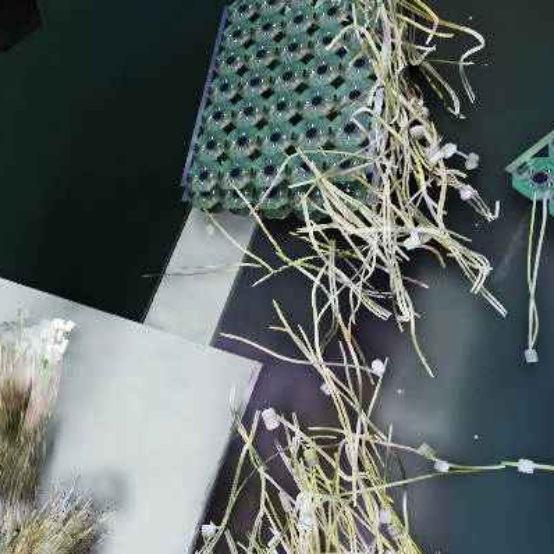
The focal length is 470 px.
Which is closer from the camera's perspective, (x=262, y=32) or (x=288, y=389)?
(x=288, y=389)

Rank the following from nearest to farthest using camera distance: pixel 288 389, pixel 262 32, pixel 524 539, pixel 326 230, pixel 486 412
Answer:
pixel 524 539, pixel 486 412, pixel 288 389, pixel 326 230, pixel 262 32

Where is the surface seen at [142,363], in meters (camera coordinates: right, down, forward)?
(-0.072, 0.047, 0.243)

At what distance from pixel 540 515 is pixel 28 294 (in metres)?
0.28

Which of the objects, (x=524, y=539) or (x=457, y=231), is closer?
(x=524, y=539)

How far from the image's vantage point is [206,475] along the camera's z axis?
8.34 inches

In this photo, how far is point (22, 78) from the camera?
0.38 m

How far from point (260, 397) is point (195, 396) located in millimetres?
33

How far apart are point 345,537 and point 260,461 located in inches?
1.80

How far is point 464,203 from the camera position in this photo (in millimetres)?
236

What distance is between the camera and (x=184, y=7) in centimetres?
35.1

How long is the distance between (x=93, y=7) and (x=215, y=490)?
379 millimetres

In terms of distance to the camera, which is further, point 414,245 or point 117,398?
point 117,398

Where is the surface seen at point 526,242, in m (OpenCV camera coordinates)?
(0.107, -0.014, 0.221)

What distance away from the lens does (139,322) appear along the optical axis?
0.843ft

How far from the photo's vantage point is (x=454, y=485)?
0.19 m

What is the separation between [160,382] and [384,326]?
0.11m

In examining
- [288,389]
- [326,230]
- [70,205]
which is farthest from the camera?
[70,205]

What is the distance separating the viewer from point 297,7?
27.1cm

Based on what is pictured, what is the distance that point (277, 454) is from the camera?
206 mm

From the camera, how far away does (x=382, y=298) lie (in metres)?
0.23

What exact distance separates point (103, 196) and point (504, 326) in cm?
23.8

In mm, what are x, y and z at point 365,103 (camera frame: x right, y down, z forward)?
(39, -79, 231)
